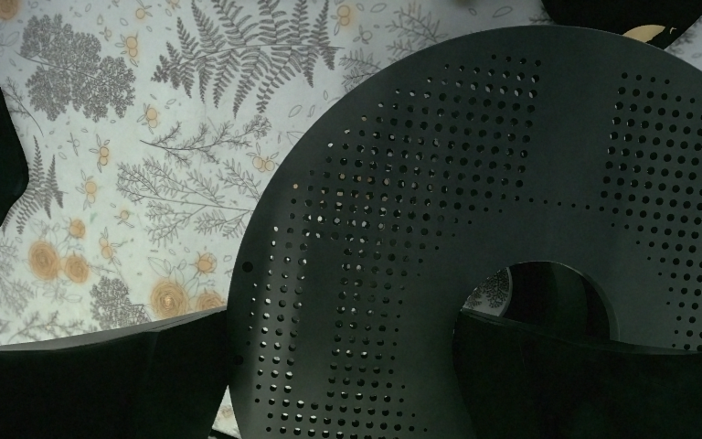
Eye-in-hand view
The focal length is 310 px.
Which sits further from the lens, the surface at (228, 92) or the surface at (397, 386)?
surface at (228, 92)
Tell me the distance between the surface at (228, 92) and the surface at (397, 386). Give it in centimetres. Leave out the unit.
24.0
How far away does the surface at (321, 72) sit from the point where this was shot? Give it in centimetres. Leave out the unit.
23.1
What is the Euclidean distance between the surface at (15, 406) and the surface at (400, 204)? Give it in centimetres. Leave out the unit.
8.7
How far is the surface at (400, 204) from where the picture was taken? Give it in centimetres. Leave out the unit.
9.8
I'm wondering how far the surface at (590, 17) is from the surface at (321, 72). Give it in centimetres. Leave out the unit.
16.6
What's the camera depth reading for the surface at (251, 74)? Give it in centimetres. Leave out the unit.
24.3
